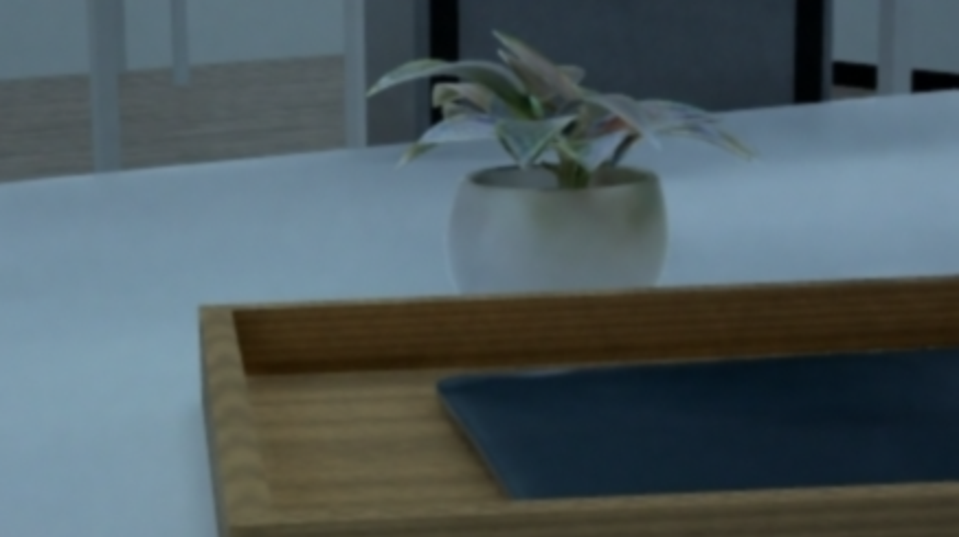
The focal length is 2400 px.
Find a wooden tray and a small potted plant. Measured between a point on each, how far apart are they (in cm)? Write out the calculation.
Wooden tray: pixel (317, 323), depth ≈ 60.0 cm
Small potted plant: pixel (521, 231), depth ≈ 66.0 cm
Gap in the image plane ≈ 6.4 cm
Depth gap = 66.0 - 60.0 = 6.0 cm
Straight-line distance = sqrt(gap in the image plane^2 + depth gap^2) = sqrt(6.4^2 + 6.0^2) = 8.8 cm
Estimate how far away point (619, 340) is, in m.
0.605
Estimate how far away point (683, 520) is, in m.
0.415
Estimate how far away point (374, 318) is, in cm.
60.1
